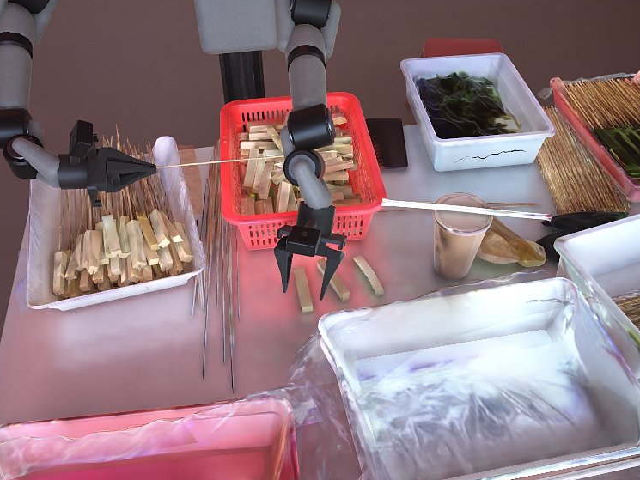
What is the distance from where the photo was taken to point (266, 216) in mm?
1011

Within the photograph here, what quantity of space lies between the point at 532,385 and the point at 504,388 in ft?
0.129

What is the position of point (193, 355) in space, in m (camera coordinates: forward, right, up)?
(0.948, -0.191, -0.174)

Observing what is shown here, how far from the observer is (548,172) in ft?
4.063

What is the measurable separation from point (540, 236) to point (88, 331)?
78.7 centimetres

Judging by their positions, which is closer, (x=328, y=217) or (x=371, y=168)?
(x=328, y=217)

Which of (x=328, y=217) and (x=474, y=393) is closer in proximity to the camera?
(x=474, y=393)

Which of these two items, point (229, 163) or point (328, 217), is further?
point (229, 163)

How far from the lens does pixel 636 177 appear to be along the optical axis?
1164 millimetres

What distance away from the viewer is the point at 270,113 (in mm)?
1259

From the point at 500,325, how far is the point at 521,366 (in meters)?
0.067

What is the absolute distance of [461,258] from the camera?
3.288ft

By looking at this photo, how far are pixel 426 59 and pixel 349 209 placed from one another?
54.2 centimetres

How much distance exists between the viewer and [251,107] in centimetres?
124.8

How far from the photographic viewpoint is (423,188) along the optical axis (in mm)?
1217

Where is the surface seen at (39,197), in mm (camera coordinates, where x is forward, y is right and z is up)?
(1128, -506, 76)

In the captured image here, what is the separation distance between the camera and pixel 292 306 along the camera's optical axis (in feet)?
3.325
